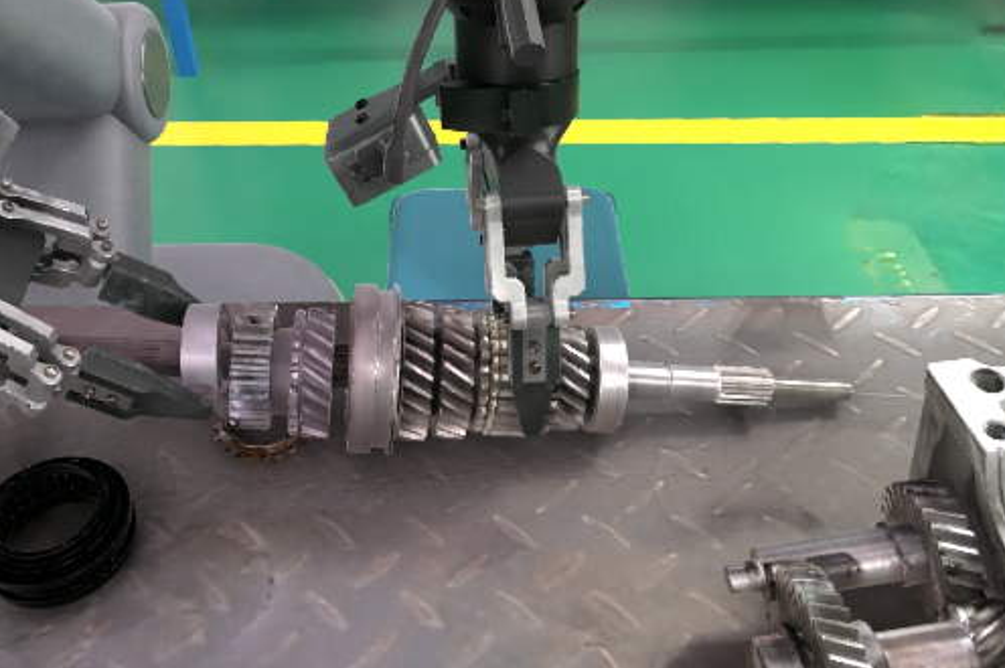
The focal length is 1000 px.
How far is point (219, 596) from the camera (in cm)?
42.2
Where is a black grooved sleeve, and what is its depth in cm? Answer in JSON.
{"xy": [57, 579], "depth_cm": 40.7}
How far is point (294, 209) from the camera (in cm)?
184.6
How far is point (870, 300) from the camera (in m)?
0.54
